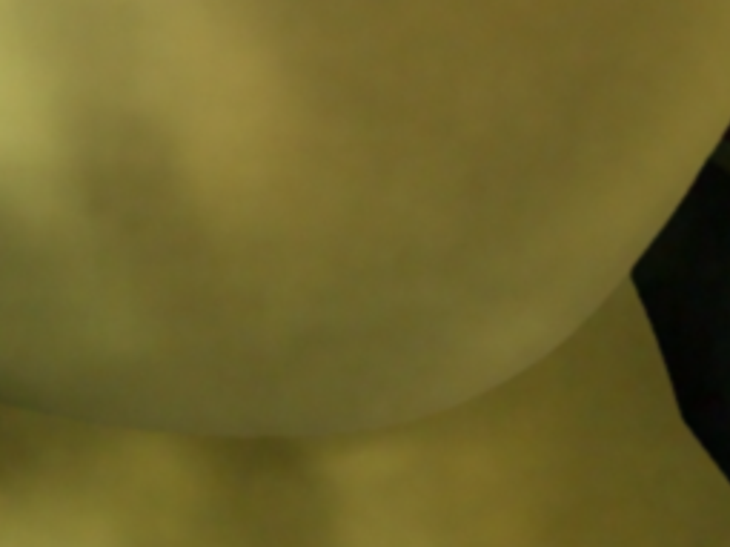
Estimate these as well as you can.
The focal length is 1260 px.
Prompt: How far apart, point to point, are the surface at (576, 98) and the surface at (699, 253) (cm)? Digits only.
Response: 2.9

Prompt: How far apart are the surface at (367, 485) and the surface at (490, 250) in real space, point to point (cm)? Digits only.
Response: 1.8

Prompt: Q: distance between the surface at (505, 413) and the surface at (407, 210) (cm)? Digits only.
Response: 2.5

Prompt: Quick one: depth of the surface at (95, 150) (cm)? Digits only.
Response: 6.2

Prompt: Tell me how far into the scene the surface at (699, 253) sits, measured from the camera. (Unit: cm) Digits only.
Response: 9.0

Prompt: How far does the camera sit from the surface at (576, 98) (cm)? Digits only.
Response: 6.5

